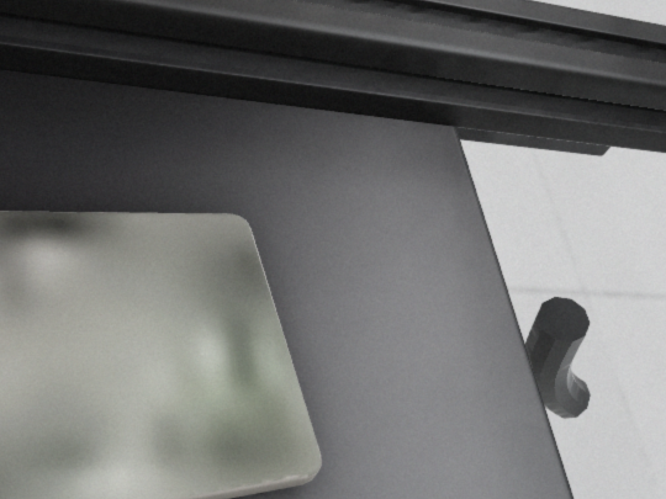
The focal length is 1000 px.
<question>Measured from the camera, is the spot at pixel [57, 383] farther than the spot at pixel [164, 101]?</question>
<answer>no</answer>
<question>Guess how far the spot at pixel [429, 218] is from the lens.</question>
<answer>I'd say 18.4 centimetres.</answer>
<question>Give me the direct distance from the spot at pixel [204, 186] to the spot at pixel [204, 461].</question>
<answer>Straight line: 5.2 centimetres.</answer>
<question>Checking: how far is the spot at pixel [199, 70] from my camera right now?</question>
<answer>It's about 17.7 centimetres away.</answer>
